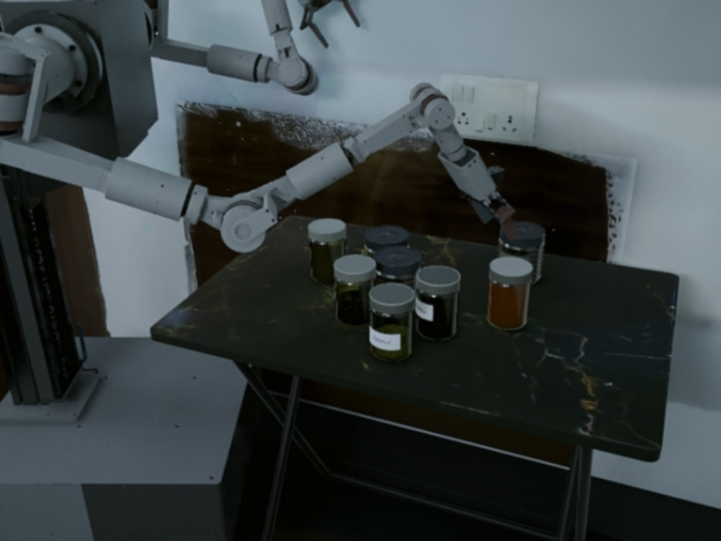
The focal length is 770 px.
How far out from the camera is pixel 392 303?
1.268 metres

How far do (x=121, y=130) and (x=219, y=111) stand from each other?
68.6 cm

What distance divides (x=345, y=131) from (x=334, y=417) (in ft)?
2.874

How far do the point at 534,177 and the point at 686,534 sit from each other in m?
0.958

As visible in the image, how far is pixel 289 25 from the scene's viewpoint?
166.2 cm

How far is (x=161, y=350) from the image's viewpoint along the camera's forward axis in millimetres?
1978

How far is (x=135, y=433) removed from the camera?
1682 millimetres

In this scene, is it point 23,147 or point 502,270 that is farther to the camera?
point 502,270

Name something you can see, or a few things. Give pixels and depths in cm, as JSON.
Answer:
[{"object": "black pepper jar", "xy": [431, 323], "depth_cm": 136.0}, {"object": "cinnamon jar", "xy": [321, 259], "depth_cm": 155.2}, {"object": "orange spice jar", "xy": [503, 316], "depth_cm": 139.2}, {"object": "clear fennel jar", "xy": [397, 332], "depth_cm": 129.0}, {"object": "white wall socket", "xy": [512, 106], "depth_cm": 172.9}]

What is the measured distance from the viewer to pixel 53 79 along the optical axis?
46.57 inches

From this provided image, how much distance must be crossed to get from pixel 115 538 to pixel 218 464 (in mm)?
271

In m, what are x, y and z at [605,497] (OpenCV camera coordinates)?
(0.638, 0.592, 2.009)

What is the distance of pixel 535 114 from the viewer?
1716 millimetres

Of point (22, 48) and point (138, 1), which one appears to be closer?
point (22, 48)

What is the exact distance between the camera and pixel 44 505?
5.154 feet

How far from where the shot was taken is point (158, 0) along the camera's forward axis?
5.632 feet

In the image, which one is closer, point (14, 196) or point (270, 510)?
point (14, 196)

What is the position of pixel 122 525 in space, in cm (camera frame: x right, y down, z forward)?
(-49.2, 52.7, 159.1)
